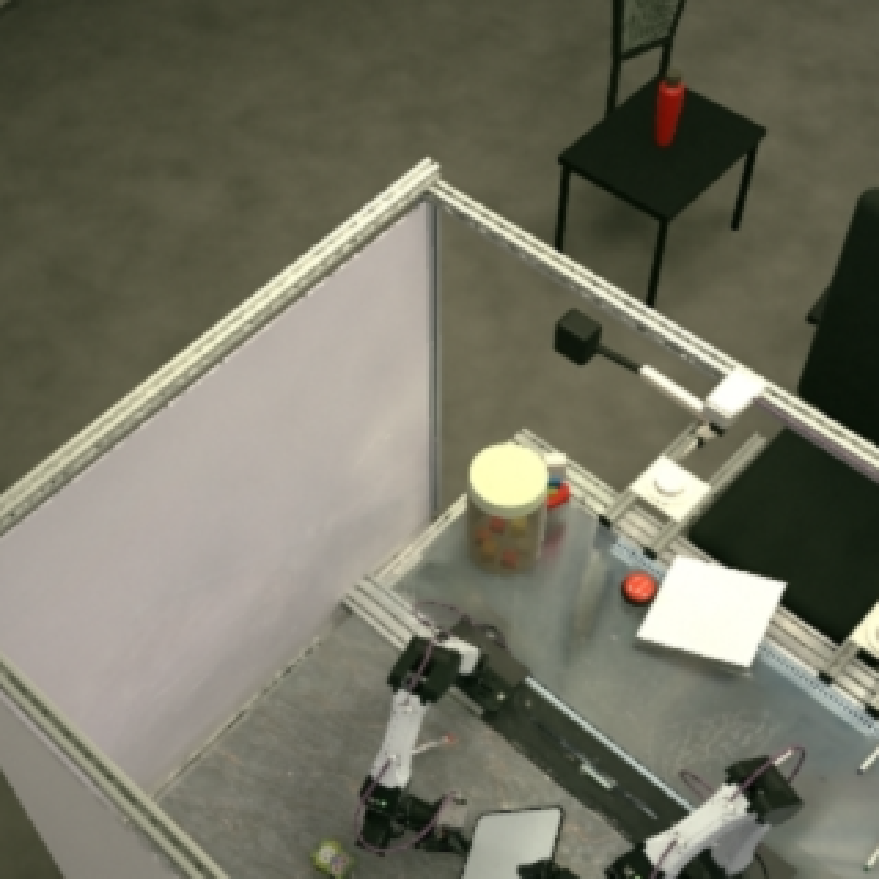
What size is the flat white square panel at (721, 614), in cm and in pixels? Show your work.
Actual span ≈ 22.3 cm
Edges: (656, 596), (765, 626)
Span in the image = √((765 − 656)² + (626 − 596)²) = 113 px
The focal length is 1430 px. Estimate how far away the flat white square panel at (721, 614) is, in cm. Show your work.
Depth = focal length × actual span ÷ span in the image = 1430 × 22.3 ÷ 113 = 282.2 cm
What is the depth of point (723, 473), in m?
3.10
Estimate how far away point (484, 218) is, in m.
2.29
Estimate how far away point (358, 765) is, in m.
2.75
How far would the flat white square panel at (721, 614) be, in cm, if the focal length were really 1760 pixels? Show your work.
Depth = focal length × actual span ÷ span in the image = 1760 × 22.3 ÷ 113 = 347.3 cm
